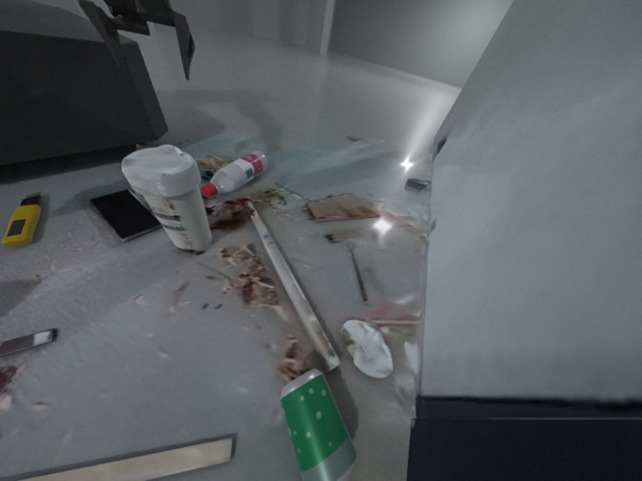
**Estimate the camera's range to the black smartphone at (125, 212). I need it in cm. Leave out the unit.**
41.7

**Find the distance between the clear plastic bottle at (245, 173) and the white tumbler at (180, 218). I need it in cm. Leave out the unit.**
27.4

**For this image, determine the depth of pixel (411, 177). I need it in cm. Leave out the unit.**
86.3

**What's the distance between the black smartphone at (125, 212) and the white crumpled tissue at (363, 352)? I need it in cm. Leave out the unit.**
56.1

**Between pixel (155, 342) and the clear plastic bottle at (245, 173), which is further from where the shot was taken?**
clear plastic bottle at (245, 173)

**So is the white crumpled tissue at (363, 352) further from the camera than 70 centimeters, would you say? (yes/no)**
no

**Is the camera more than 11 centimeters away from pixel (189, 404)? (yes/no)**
yes

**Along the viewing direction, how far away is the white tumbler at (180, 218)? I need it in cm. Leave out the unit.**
32.1

